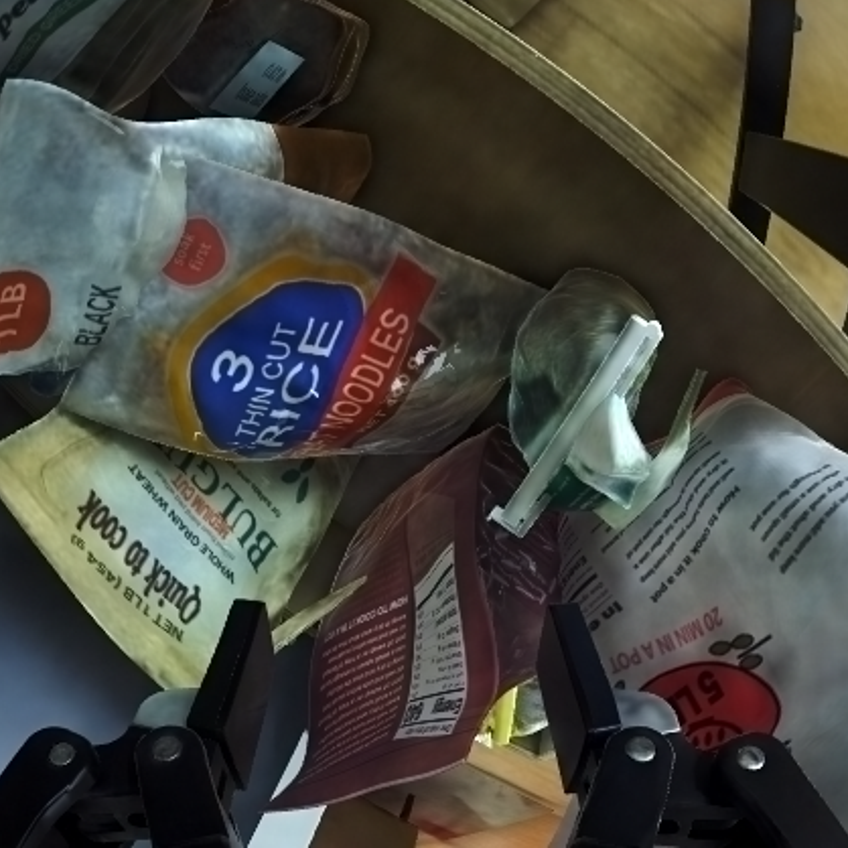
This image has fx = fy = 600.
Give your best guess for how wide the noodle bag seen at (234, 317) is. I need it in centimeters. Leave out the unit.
11.9

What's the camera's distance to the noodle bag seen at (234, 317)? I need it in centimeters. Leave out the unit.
23.0

